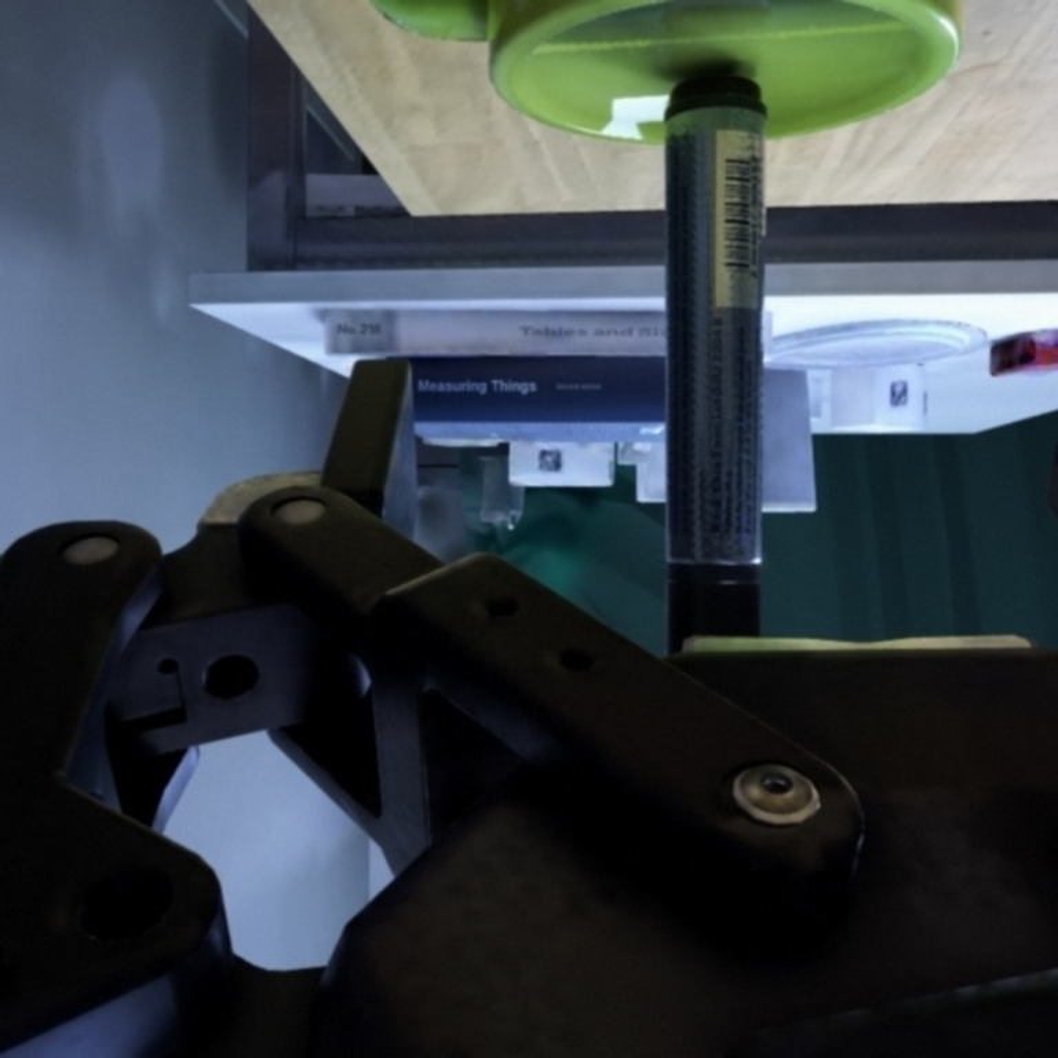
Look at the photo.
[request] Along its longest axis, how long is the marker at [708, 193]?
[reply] 9.1cm.
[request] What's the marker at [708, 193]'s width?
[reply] 1.8cm.
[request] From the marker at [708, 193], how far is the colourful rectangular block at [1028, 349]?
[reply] 76.4cm.
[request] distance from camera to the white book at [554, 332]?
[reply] 81.8cm.
